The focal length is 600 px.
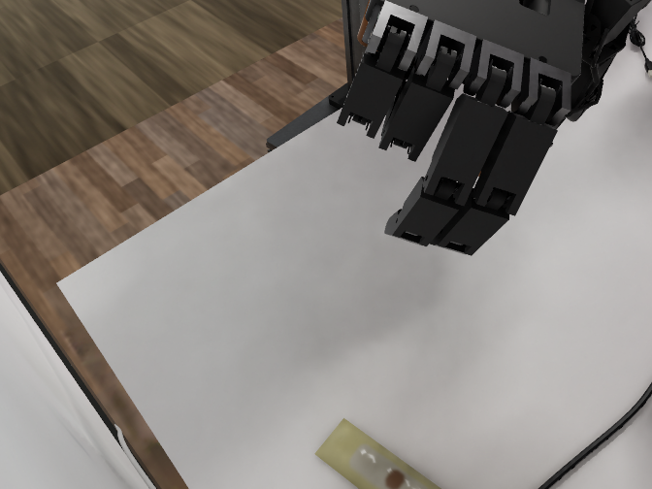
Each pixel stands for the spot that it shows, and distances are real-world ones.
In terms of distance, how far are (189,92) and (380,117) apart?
199.0 cm

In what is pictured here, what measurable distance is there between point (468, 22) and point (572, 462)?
0.365 metres

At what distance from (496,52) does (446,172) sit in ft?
0.225

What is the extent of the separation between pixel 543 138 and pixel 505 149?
2.2 cm

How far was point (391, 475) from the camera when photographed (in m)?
0.490

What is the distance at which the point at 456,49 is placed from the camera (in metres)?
0.328

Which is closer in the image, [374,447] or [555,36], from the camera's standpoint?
[555,36]

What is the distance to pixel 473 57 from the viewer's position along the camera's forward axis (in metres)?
0.335

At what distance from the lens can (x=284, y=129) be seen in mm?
1367

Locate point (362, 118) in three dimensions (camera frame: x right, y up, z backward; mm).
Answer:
(22, 76, -362)

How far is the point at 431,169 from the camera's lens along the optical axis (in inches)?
13.72

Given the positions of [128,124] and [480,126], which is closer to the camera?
[480,126]

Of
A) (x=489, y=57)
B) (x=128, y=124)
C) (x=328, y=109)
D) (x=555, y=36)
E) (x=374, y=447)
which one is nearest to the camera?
(x=489, y=57)

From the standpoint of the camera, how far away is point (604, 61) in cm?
40.3

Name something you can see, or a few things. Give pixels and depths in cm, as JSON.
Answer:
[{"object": "yellow-green packet", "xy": [401, 486], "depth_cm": 48.6}]

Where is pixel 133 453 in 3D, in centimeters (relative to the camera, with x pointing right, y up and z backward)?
(-40.0, -43.5, -123.5)

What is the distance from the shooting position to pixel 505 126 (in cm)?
33.9

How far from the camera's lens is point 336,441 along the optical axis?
0.520m
